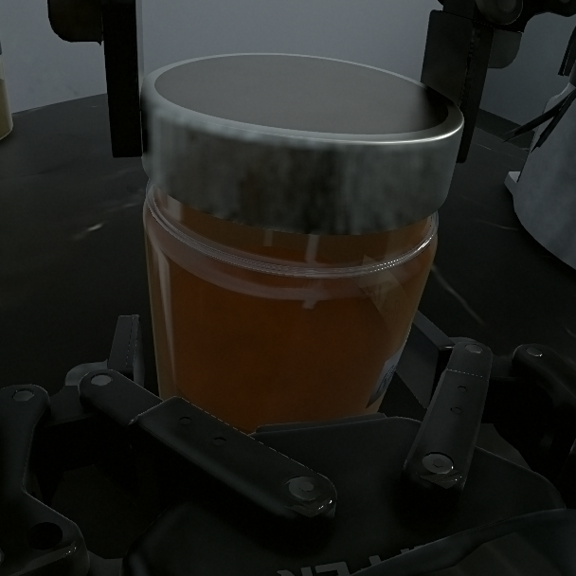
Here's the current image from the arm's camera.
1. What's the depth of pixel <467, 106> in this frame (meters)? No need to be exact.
0.11 metres
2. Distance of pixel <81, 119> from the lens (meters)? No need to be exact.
0.42 metres
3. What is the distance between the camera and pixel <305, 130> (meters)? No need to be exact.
0.08 metres
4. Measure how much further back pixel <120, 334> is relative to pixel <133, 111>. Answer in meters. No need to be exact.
0.04 metres
